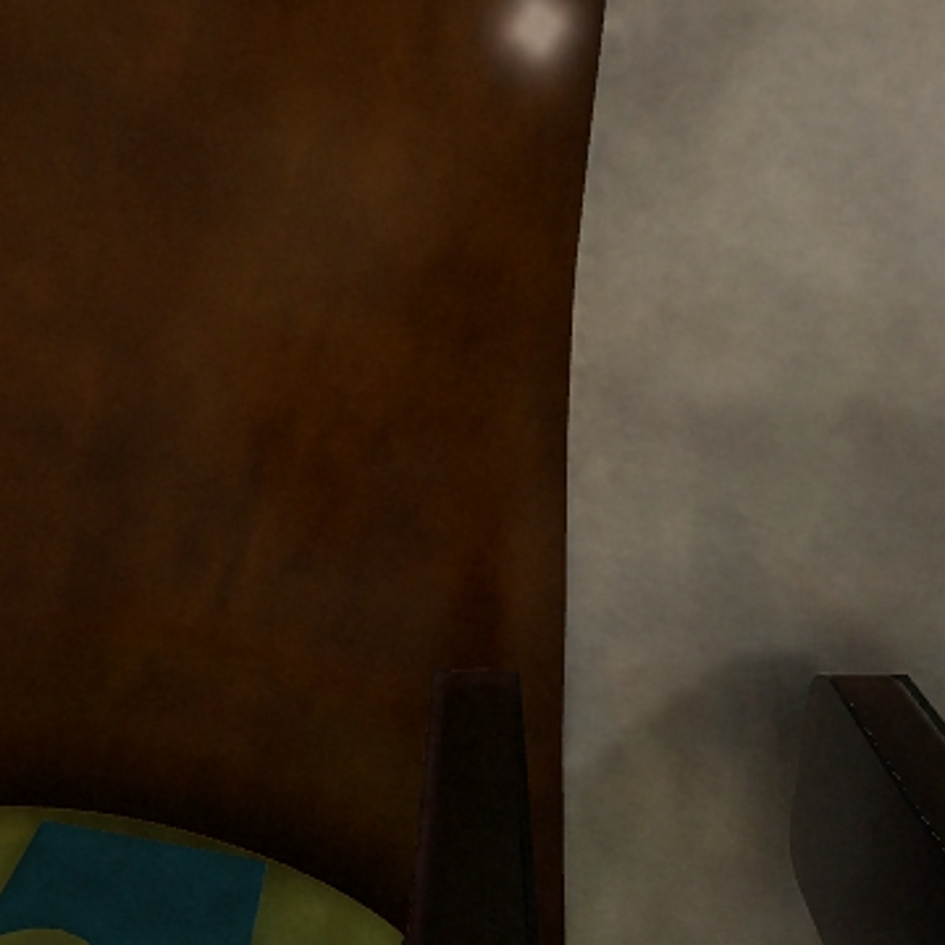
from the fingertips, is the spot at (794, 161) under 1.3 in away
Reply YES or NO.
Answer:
NO
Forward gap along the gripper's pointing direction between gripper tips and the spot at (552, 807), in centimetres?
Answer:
1.2
